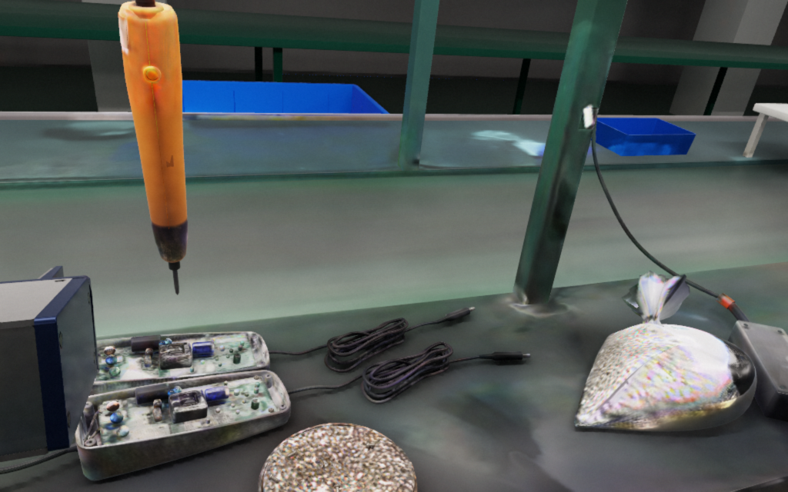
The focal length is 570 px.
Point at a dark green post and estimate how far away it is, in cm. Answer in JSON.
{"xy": [552, 182], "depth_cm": 73.0}
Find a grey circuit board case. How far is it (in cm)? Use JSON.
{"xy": [188, 425], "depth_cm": 52.4}
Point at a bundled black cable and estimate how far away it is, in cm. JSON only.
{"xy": [378, 374], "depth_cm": 64.0}
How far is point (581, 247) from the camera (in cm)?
103.3
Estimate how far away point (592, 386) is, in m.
0.643
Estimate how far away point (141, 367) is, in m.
0.581
